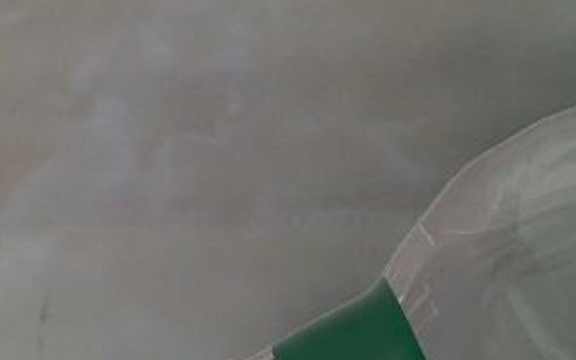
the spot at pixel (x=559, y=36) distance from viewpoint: 9 inches.
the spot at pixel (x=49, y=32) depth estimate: 10 inches.
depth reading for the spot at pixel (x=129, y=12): 10 inches.
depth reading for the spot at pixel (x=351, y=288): 9 inches.
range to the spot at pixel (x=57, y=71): 10 inches.
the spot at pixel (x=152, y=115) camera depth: 9 inches.
